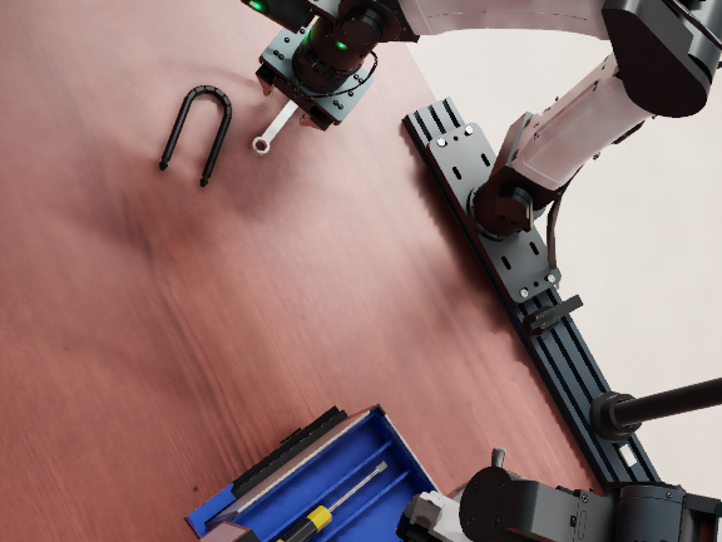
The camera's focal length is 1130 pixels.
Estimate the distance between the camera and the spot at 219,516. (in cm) 96.6
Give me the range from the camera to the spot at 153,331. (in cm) 108.8
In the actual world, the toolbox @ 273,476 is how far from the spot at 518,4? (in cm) 44.7
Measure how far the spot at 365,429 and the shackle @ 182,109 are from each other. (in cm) 38.9
